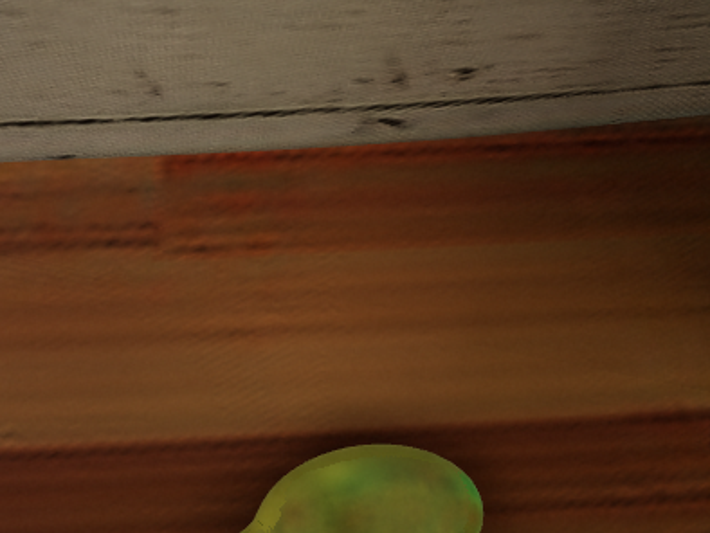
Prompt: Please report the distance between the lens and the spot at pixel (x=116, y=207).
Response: That's 18.6 centimetres.

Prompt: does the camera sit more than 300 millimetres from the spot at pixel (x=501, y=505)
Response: no

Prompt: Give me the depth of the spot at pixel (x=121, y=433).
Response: 17.5 centimetres or so.

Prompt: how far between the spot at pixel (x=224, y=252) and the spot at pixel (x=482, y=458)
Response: Around 5.2 centimetres.

